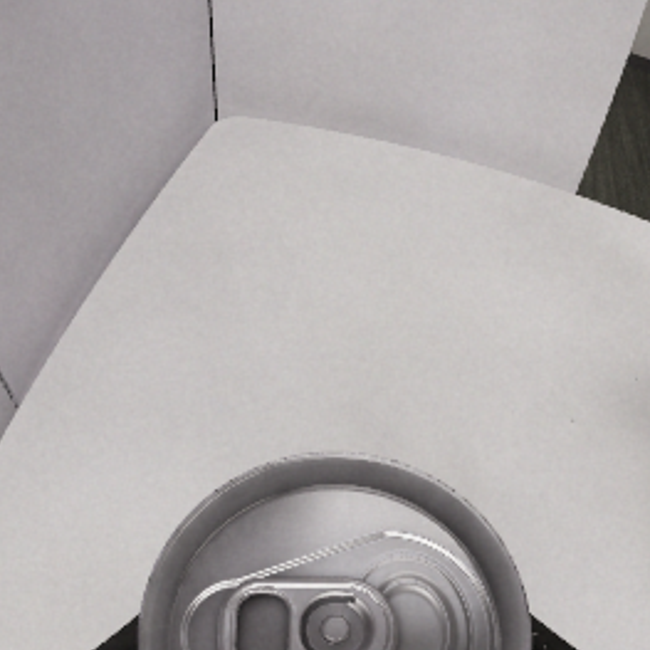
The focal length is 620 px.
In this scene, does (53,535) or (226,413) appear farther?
(226,413)

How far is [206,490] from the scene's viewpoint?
1.210 feet

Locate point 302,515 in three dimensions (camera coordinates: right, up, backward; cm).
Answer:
(-0.3, -2.8, -8.8)

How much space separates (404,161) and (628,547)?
1.361ft

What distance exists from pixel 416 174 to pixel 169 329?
0.970 ft

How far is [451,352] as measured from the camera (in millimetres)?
456

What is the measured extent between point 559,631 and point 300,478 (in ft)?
1.028

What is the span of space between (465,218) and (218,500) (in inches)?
20.20

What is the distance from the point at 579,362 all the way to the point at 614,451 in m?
0.079

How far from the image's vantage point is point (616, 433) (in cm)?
42.1

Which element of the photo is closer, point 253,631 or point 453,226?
point 253,631

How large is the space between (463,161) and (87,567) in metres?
0.516

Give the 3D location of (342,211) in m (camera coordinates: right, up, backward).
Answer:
(0.016, 0.102, -0.554)

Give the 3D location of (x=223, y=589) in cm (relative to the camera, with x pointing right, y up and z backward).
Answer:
(-1.4, -3.7, -8.0)

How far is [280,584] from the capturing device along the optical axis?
0.259ft

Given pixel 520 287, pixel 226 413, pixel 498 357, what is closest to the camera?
pixel 226 413

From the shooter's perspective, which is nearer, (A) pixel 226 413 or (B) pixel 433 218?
(A) pixel 226 413

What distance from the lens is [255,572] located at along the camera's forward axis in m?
0.081

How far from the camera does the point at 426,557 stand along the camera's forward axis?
84 millimetres

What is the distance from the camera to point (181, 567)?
0.083 m

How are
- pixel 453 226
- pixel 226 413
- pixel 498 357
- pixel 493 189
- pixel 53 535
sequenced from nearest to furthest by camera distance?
1. pixel 53 535
2. pixel 226 413
3. pixel 498 357
4. pixel 453 226
5. pixel 493 189

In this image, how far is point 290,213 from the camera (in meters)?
0.548

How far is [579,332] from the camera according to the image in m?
0.483
